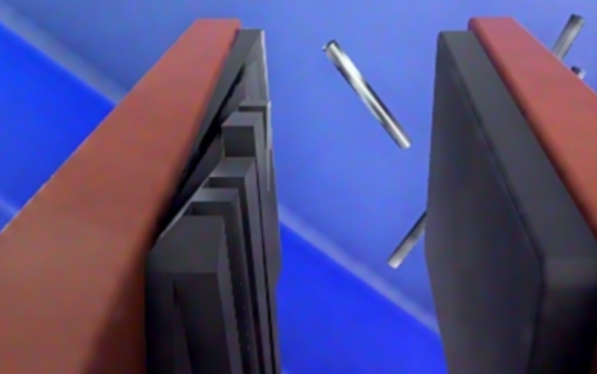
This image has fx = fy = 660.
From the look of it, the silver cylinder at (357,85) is 4.2in from the camera.
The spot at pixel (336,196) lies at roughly 4.8in from the camera.
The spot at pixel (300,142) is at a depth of 4.6in.
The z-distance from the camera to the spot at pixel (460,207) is 1.9in.
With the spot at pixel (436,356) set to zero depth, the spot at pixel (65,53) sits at -0.9in.
